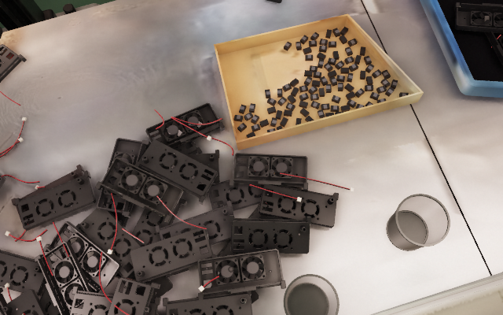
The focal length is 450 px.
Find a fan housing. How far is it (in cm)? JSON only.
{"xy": [287, 205], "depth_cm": 79.9}
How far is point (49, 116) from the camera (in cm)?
92.5
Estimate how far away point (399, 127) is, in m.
0.869
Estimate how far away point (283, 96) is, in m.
0.904
